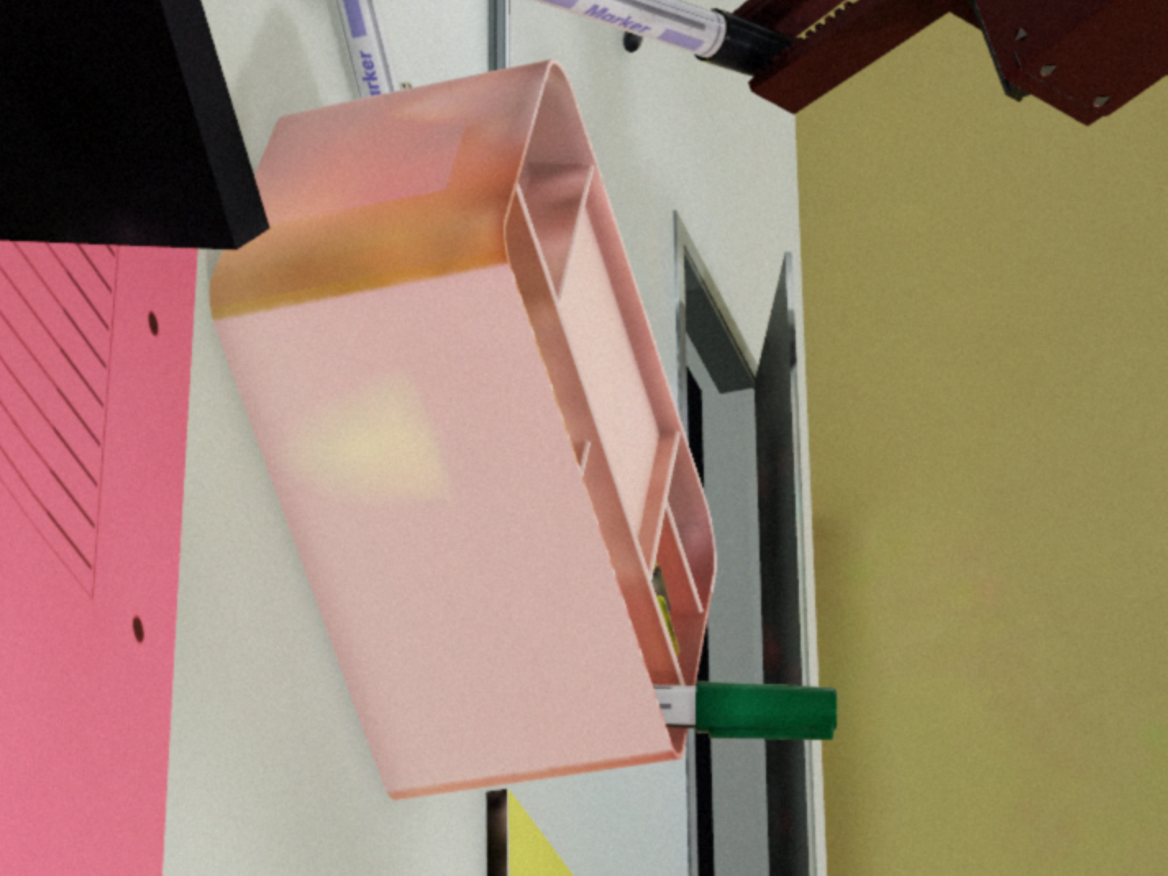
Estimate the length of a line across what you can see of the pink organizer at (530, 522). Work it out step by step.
True span ≈ 22.5 cm
Edge pixels: (359, 98), (576, 774)
Apparent span = sqrt((576 - 359)^2 + (774 - 98)^2) = 710 px
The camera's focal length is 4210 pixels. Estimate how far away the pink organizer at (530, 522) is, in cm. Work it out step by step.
Depth = focal length * true span / apparent span = 4210 * 22.5 / 710 = 133.4 cm
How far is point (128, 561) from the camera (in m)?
1.14
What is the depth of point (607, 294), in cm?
138.4
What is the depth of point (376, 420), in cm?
128.1
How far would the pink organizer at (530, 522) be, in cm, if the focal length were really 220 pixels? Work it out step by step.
Depth = focal length * true span / apparent span = 220 * 22.5 / 710 = 7.0 cm
